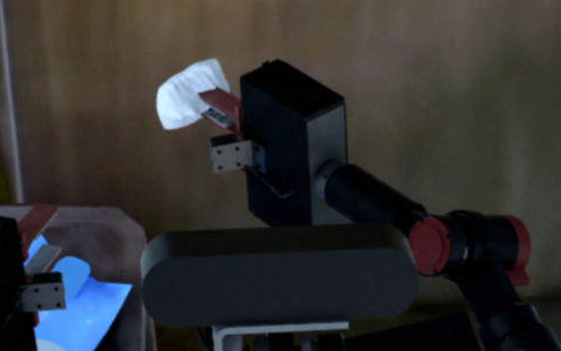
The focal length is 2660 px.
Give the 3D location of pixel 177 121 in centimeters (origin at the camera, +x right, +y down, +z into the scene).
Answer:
(-9.1, -4.7, 233.5)

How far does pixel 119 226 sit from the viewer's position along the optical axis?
2500 millimetres

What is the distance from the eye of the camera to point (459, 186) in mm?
2901

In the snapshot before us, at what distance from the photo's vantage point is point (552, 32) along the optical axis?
270.3 cm

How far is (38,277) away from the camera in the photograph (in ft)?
7.104

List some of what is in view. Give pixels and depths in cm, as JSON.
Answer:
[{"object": "white wet wipe", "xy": [181, 90], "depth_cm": 232.7}]

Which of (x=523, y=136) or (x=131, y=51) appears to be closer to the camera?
(x=131, y=51)

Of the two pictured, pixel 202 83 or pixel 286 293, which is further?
pixel 202 83

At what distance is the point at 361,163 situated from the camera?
2847 millimetres

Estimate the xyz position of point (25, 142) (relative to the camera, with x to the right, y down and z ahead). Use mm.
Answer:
(-263, -34, 2755)

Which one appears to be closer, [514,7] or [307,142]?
[307,142]

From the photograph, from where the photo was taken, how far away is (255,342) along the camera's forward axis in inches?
59.78

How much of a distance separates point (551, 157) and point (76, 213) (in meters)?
0.611

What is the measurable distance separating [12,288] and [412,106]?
740 mm

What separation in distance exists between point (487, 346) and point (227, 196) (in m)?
0.791

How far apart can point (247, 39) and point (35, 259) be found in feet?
1.641

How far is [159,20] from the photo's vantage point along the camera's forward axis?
103.18 inches

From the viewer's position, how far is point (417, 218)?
2149 mm
